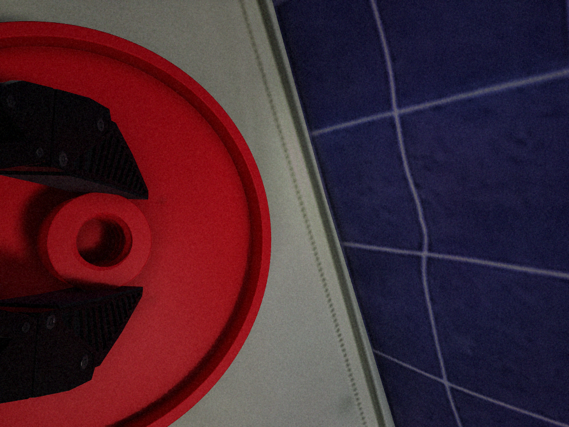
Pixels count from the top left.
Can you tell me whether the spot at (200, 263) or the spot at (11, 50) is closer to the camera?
spot at (11, 50)
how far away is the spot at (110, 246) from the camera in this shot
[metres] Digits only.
0.209
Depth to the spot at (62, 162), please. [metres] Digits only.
0.133
